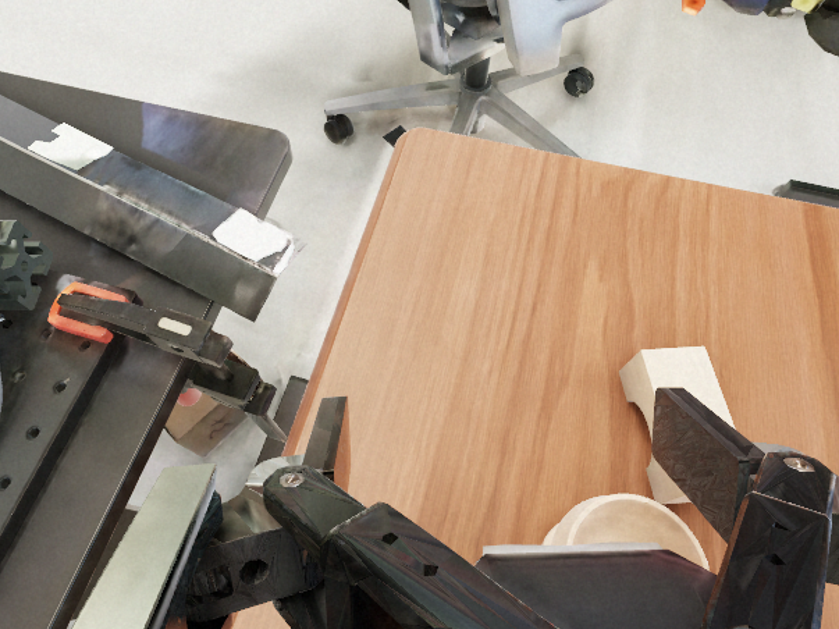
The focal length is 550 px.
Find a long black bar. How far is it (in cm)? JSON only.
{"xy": [7, 139], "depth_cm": 37.9}
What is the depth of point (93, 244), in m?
0.359
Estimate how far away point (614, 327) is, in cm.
28.1
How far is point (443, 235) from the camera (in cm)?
31.0
